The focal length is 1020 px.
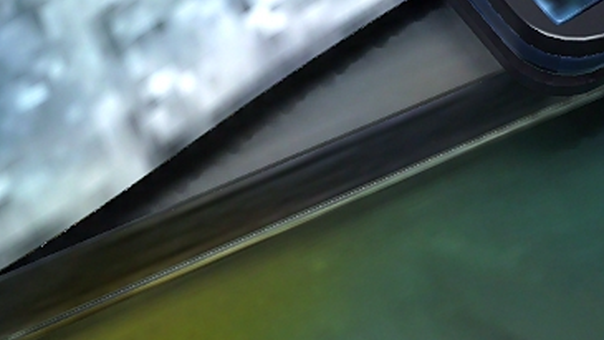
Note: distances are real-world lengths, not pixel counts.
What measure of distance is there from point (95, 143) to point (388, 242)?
62 millimetres

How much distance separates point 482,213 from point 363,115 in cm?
3.5

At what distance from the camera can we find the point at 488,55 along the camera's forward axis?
0.577 feet

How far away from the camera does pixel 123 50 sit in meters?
0.156

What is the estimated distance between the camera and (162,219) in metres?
0.170

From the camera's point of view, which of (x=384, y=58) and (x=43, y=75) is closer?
(x=43, y=75)

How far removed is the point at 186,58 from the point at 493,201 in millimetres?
68

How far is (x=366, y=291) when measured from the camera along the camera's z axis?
0.185 m

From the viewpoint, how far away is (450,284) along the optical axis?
0.185m

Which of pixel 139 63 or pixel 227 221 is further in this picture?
pixel 227 221

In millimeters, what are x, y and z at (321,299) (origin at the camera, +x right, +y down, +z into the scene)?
(4, 23, 185)

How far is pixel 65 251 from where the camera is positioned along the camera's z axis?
0.541ft

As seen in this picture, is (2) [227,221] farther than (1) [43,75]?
Yes

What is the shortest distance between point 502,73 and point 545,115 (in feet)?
0.078

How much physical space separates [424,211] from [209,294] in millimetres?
43

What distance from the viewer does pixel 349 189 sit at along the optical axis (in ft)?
0.627

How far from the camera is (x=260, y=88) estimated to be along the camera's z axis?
0.161 meters

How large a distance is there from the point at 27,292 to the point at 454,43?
8.4cm

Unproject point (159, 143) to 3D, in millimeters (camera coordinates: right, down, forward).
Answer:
(-21, -4, 155)

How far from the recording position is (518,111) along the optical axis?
0.634 feet

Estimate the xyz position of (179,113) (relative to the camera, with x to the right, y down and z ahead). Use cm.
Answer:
(-1.8, -0.9, 15.6)
